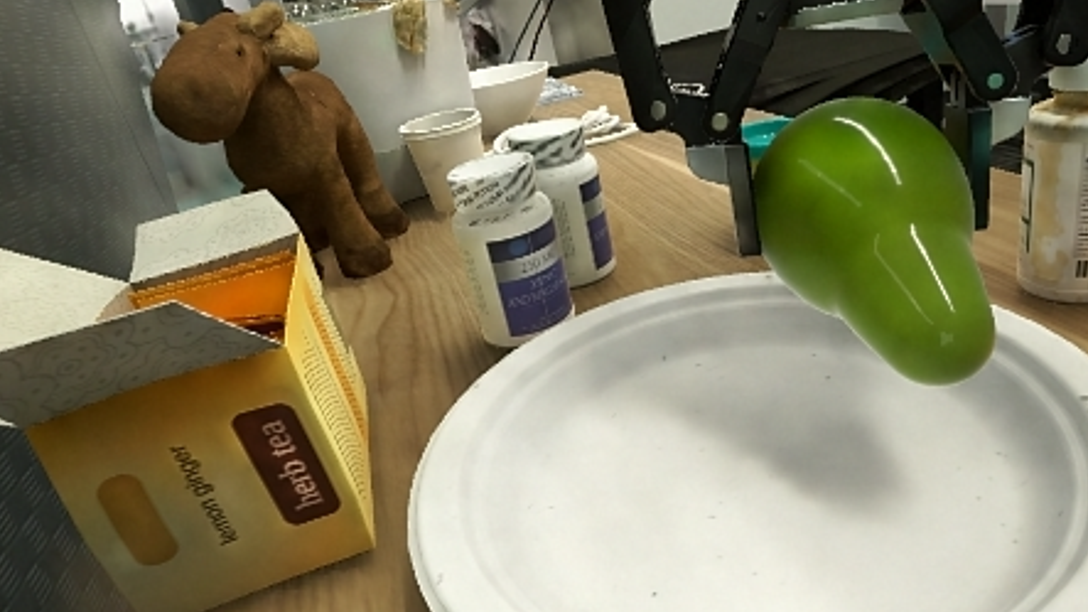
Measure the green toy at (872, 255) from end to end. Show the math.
Real span: about 8.0 cm
Edge pixels: (844, 98), (893, 368)
Span in the image = sqrt((893 - 844)^2 + (368 - 98)^2) = 274 px
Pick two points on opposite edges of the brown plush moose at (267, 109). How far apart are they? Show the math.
Real span: about 18.2 cm
Edge pixels: (179, 22), (396, 235)
Span in the image = sqrt((396 - 179)^2 + (235 - 22)^2) = 304 px
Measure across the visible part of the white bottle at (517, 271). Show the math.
Real span: about 4.3 cm
Edge pixels: (469, 284), (561, 261)
Span in the image = sqrt((561 - 469)^2 + (284 - 261)^2) = 95 px
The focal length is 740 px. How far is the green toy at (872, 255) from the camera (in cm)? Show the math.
Depth = focal length * real span / span in the image = 740 * 8.0 / 274 = 21.6 cm
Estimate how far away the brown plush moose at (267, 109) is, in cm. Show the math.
Depth = focal length * real span / span in the image = 740 * 18.2 / 304 = 44.3 cm
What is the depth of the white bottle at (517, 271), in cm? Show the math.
Depth = focal length * real span / span in the image = 740 * 4.3 / 95 = 33.5 cm
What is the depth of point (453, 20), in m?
0.572
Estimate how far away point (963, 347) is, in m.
0.183
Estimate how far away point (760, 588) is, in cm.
19.8
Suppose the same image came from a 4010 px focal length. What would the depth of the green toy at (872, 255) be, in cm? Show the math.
Depth = focal length * real span / span in the image = 4010 * 8.0 / 274 = 117.1 cm
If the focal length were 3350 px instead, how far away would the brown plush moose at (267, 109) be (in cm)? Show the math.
Depth = focal length * real span / span in the image = 3350 * 18.2 / 304 = 200.6 cm
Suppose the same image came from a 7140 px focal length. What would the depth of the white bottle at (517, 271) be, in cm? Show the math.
Depth = focal length * real span / span in the image = 7140 * 4.3 / 95 = 323.2 cm
